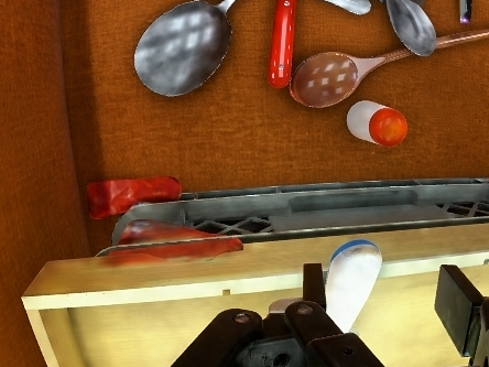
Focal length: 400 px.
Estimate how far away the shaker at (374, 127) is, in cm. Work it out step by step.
Physical size ≈ 2.9 cm
Endpoints: (370, 142), (382, 105)
Size in pixels = √((382 − 370)² + (142 − 105)²) = 39 px
Depth = focal length × physical size ÷ size in pixels = 400 × 2.9 ÷ 39 = 29.7 cm
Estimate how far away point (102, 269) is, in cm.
20.0
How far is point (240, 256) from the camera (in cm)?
21.6
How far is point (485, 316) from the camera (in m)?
0.112
